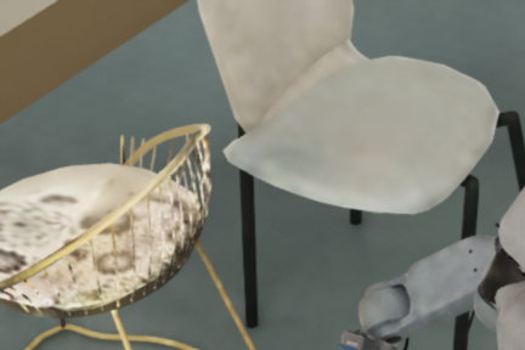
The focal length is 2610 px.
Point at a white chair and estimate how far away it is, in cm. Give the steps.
Position in the image: (320, 136)
Edge pixels: (230, 163), (520, 119)
Size in pixels = sqrt((520 - 230)^2 + (163 - 119)^2) = 293 px
Actual size ≈ 52.7 cm
Distance from the camera = focal length * actual size / size in pixels = 2610 * 52.7 / 293 = 469.4 cm
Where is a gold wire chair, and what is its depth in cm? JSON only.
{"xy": [113, 215], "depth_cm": 412.9}
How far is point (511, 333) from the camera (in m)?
3.695
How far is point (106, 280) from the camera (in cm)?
435.2
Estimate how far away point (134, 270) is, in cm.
427.9
